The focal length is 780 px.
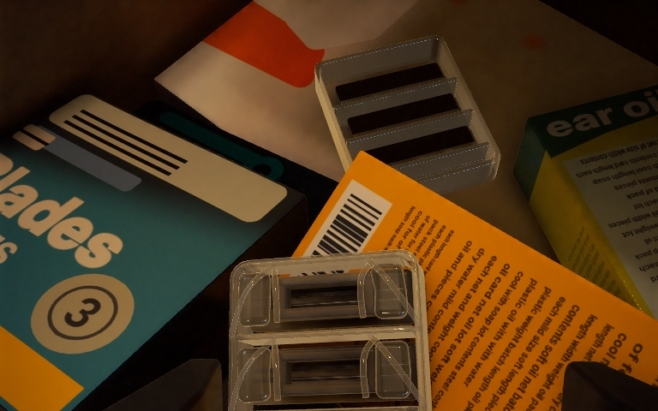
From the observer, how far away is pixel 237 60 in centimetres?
25.5

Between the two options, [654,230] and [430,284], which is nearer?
[430,284]

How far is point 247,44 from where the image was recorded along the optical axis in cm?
25.8

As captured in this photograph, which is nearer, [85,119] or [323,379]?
[323,379]

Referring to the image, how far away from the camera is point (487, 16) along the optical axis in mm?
265

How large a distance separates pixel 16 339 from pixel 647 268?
145 millimetres

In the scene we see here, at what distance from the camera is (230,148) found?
23.1cm

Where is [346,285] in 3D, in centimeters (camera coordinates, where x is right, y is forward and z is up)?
(0.4, 15.7, -1.6)

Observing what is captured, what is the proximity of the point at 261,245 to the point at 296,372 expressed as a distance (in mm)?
38

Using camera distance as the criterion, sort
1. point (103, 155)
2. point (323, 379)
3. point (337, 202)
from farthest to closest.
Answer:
point (103, 155), point (337, 202), point (323, 379)

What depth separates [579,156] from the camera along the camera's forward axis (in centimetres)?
20.4

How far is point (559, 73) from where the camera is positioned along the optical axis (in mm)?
252

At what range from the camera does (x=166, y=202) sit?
0.632 ft

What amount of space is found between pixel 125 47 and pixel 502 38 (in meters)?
0.122

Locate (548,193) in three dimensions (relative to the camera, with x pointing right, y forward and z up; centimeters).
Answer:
(5.9, 21.1, 0.3)

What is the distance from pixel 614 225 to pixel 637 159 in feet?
0.073

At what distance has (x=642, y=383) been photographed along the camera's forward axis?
0.314 feet
